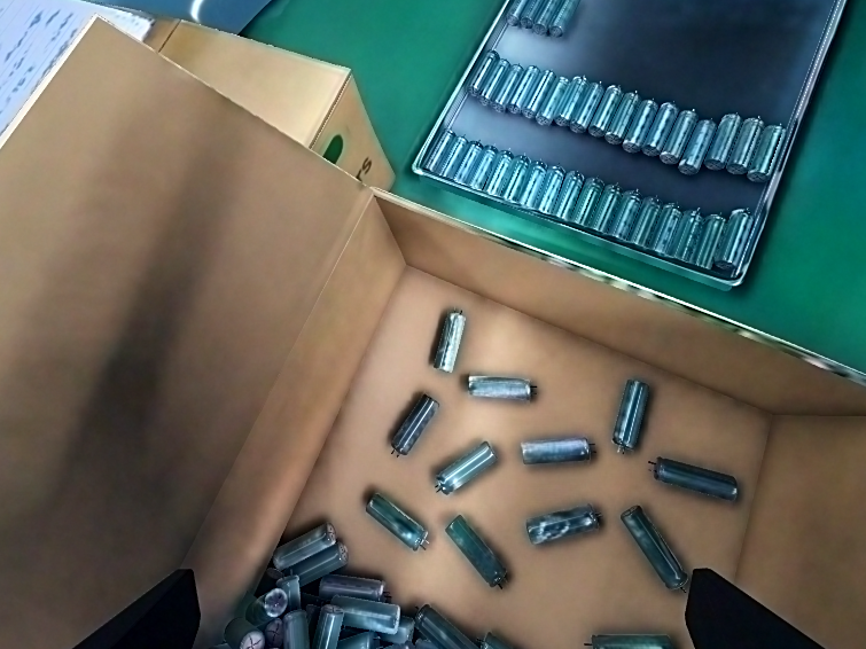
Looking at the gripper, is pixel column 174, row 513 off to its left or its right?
Left, judging by the image.
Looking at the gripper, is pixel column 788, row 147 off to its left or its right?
Right, judging by the image.
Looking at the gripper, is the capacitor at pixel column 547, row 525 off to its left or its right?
Right, judging by the image.
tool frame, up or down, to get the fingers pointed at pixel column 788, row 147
It's up in the gripper's frame.
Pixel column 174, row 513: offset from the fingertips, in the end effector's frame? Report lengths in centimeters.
It's 11.0 cm left, 6.1 cm down and 8.6 cm forward.
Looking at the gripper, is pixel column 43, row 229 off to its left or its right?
Left, judging by the image.
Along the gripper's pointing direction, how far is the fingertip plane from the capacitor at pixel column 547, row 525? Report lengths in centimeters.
Looks like 14.8 cm.
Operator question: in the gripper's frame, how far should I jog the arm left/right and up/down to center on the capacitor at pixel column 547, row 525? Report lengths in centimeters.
Move 6.7 cm right and 12.7 cm down.
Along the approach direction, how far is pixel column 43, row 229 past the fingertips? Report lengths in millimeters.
Roughly 57 mm.
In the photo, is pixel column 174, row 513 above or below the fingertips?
Pixel column 174, row 513 appears above the fingertips in the photo.
